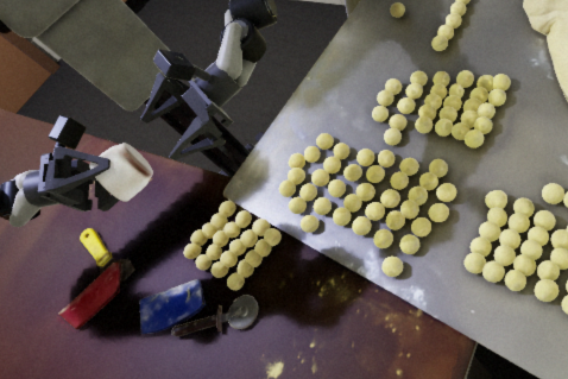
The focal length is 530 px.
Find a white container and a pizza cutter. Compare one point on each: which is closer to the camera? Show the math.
White container: at (125, 181), depth ~ 77.2 cm
Pizza cutter: at (243, 319), depth ~ 93.3 cm
Depths: 77.2 < 93.3
Closer to the camera: white container
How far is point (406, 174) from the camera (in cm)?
95.9
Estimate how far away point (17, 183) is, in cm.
81.7
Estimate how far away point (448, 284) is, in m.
0.850
